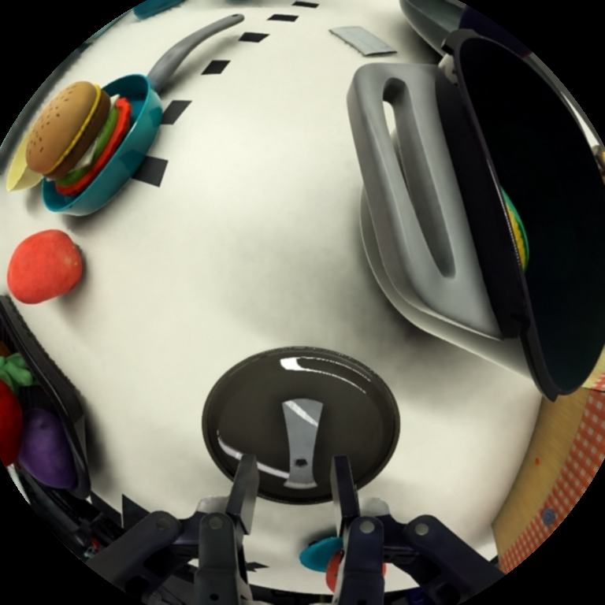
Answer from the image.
The range from the camera to the teal pan at pixel x=141, y=128 is 8.7 cm.
From the lens, the pot at pixel x=452, y=193 is about 3.0 cm away.
Along the camera's viewing axis, the toy burger at pixel x=86, y=159 is 7.7 cm out.
Relative to the camera, point x=436, y=439 sits at a depth of 11.7 cm.
The distance separating the teal pan at pixel x=141, y=128 and point x=436, y=439 is roughly 26.5 cm.
Relative to the camera, the red toy fruit at pixel x=59, y=272 sits at a depth of 8.4 cm.
The actual distance between the toy burger at pixel x=86, y=159 and the pot at pixel x=452, y=193 is close to 17.2 cm.
